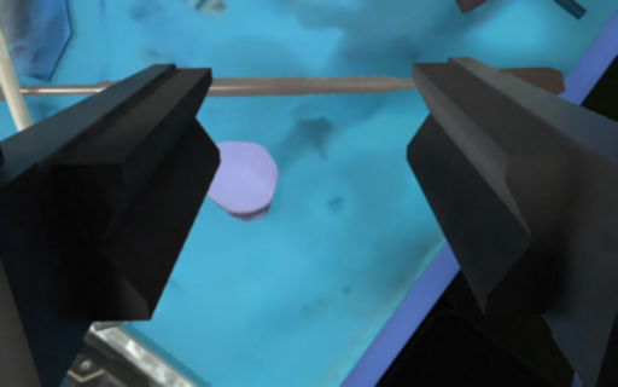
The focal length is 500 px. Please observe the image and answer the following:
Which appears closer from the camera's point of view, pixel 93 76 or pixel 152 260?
pixel 152 260

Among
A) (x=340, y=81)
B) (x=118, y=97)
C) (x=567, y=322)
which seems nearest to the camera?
(x=567, y=322)

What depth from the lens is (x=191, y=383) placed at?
0.423 feet

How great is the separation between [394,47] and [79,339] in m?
0.11

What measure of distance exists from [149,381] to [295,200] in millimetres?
60

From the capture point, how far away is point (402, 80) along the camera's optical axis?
0.13m

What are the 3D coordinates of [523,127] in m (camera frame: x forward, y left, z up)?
(0.062, -0.027, 0.008)

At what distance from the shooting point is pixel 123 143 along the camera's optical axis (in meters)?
0.06

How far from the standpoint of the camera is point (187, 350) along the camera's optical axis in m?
0.13

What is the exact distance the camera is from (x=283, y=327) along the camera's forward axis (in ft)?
0.44

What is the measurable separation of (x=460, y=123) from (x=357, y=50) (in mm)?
72

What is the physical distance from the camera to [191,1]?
13.4cm

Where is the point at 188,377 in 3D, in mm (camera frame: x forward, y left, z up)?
(133, 32, -49)

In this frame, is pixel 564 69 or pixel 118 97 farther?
pixel 564 69

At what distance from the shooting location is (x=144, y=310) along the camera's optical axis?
0.06m

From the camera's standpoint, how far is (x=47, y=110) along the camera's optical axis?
5.20 inches

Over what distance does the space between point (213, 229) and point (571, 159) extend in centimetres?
9.7
